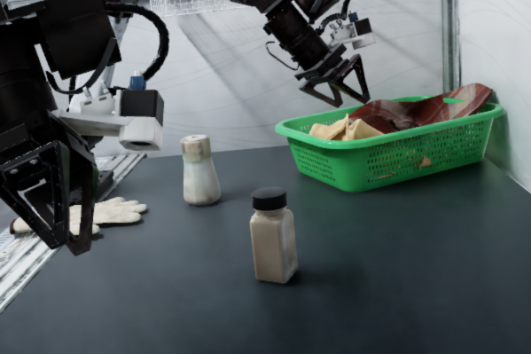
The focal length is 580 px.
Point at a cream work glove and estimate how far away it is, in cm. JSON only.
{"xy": [102, 210], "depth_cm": 100.0}
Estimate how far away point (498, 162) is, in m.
1.103
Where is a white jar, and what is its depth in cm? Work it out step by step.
Location: (196, 191)
Endpoints: (196, 160), (204, 204)
Size in the image = sqrt((204 - 196)**2 + (204 - 160)**2) = 45 px
Actual size ~ 7.7 cm
Distance from the camera = focal length * actual size / size in the image = 580 * 7.7 / 45 = 99.2 cm
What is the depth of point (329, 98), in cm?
105.6
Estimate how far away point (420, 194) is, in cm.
93.5
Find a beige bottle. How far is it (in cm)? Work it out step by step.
Location: (268, 263)
Endpoints: (270, 211), (277, 282)
Size in the image = sqrt((277 - 270)**2 + (282 - 211)**2) = 71 px
Actual size ~ 8.8 cm
Distance from the camera = focal length * actual size / size in the image = 580 * 8.8 / 71 = 71.9 cm
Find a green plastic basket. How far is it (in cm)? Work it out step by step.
Location: (344, 160)
Endpoints: (295, 161), (492, 122)
Size in the image = sqrt((492 - 295)**2 + (161 - 122)**2) = 201 px
Actual size ~ 35.7 cm
Distance from the camera = focal length * actual size / size in the image = 580 * 35.7 / 201 = 103.0 cm
